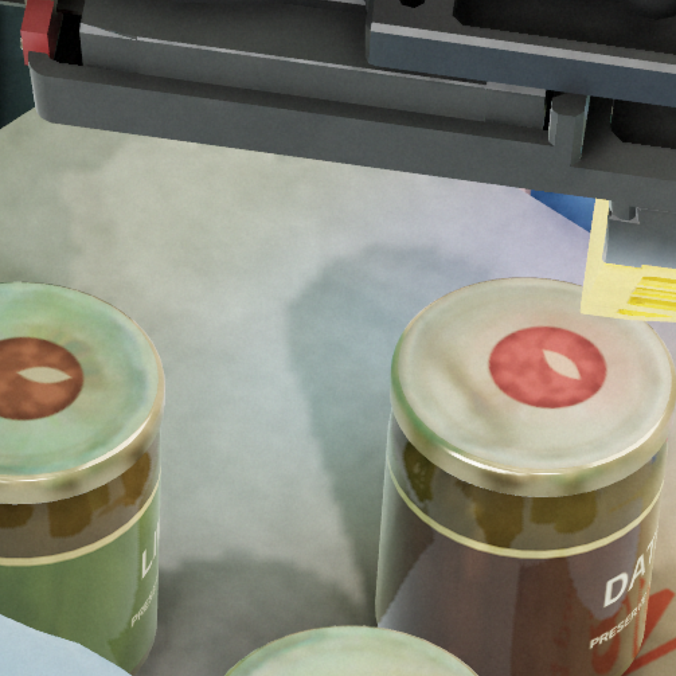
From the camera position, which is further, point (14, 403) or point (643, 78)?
point (14, 403)

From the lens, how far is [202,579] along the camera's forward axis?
2.703 ft

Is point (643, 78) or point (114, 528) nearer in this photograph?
point (643, 78)

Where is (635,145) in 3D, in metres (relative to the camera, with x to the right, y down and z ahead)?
(0.026, -0.017, 0.394)

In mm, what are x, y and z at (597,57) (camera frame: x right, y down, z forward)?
(21, -23, 379)

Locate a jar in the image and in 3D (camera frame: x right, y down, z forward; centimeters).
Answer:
(510, 507), at (2.9, 2.8, 76.6)

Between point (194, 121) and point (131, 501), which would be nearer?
point (194, 121)

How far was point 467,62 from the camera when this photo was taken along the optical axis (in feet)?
1.255

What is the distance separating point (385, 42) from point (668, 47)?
0.94 inches

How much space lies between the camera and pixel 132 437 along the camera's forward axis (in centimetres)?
76.0

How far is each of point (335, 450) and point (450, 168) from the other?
454mm

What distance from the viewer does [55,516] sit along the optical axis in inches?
29.95

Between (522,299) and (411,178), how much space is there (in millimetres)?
120

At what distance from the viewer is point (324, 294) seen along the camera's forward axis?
34.63 inches

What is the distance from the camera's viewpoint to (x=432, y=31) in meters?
0.380

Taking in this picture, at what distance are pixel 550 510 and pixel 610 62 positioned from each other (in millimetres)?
391

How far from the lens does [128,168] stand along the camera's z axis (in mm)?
904

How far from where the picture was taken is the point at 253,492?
84.0 centimetres
